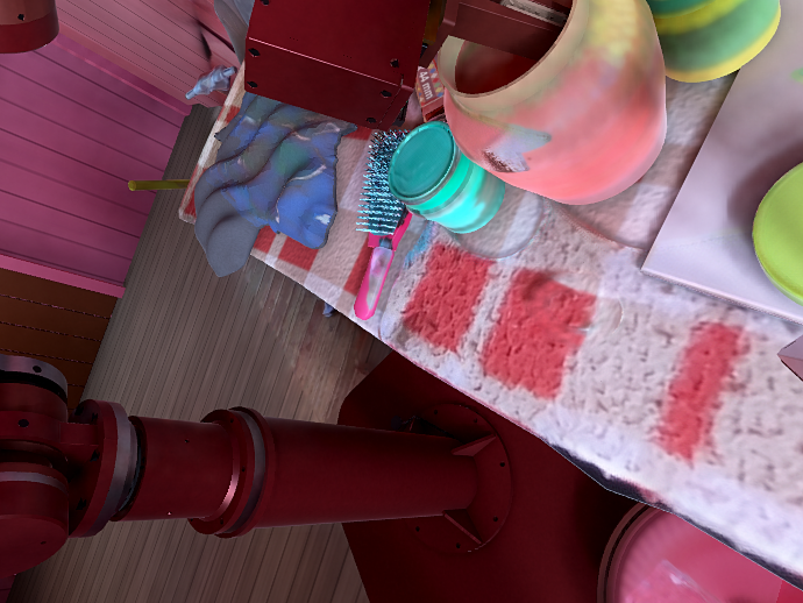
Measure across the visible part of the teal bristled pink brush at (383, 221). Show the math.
True size ≈ 15.7 cm
Opposite edges: (375, 310), (393, 131)
Size in pixels = √((393 - 375)² + (310 - 131)²) = 180 px
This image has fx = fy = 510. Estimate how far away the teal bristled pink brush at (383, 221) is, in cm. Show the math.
Distance = focal length · true size / size in pixels = 510 · 15.7 / 180 = 44.5 cm
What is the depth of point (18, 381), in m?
0.45
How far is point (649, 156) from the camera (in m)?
0.30
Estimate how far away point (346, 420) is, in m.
1.13
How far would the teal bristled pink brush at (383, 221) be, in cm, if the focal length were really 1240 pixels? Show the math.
Distance = focal length · true size / size in pixels = 1240 · 15.7 / 180 = 108.2 cm
